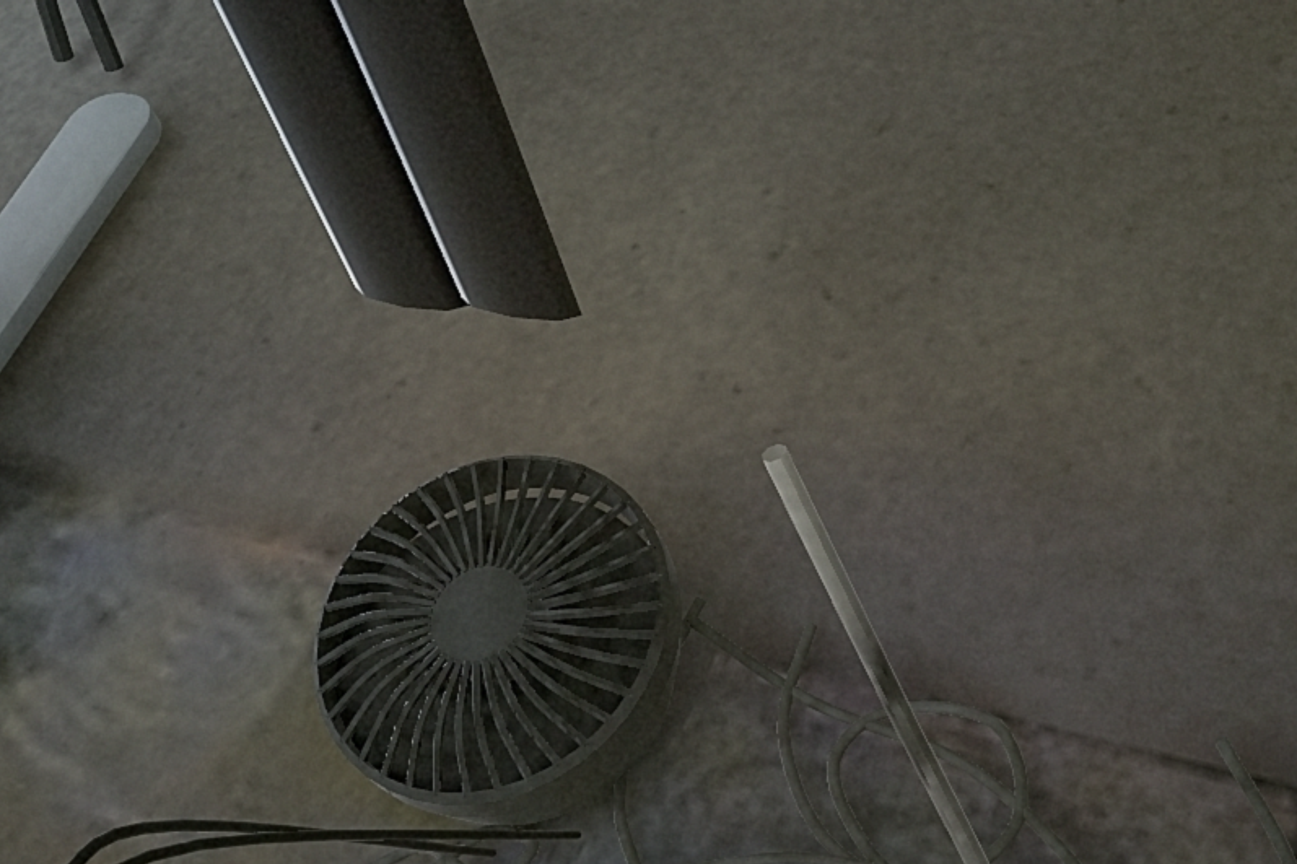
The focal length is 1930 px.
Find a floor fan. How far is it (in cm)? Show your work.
Location: (446, 659)
Edge pixels: (459, 819), (539, 455)
Span in the image = √((539 − 459)² + (819 − 455)²) = 373 px
Real span ≈ 21.2 cm
Distance from the camera = focal length × real span / span in the image = 1930 × 21.2 / 373 = 109.7 cm
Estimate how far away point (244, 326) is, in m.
1.336
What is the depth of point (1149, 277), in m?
1.183
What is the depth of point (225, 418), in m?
1.288
